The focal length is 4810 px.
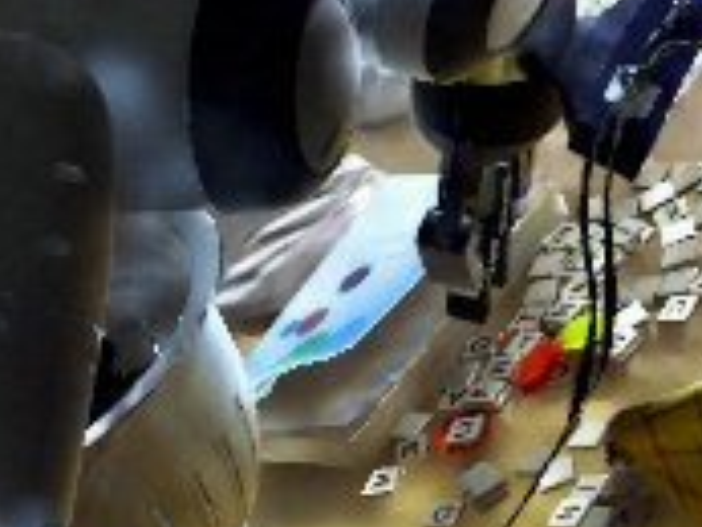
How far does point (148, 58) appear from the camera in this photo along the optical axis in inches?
72.16

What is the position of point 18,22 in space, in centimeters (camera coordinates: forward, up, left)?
(184.6, 9.3, 12.8)

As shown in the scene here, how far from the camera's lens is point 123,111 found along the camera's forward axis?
1837 millimetres

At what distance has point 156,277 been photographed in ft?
8.32

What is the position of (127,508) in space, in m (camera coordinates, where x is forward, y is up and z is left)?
(2.399, -0.123, 0.111)

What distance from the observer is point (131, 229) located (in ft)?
8.29

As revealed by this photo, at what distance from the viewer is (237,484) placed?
2453mm

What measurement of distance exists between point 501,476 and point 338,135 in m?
0.59

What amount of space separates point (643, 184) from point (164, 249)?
267mm

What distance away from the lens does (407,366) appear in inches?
99.72

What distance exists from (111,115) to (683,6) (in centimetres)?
60.7

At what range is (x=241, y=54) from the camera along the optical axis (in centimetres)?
182.4

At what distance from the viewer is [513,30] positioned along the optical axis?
7.401 ft

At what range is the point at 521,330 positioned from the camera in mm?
2535

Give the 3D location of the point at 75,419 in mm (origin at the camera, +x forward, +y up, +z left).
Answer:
(1766, -57, 101)
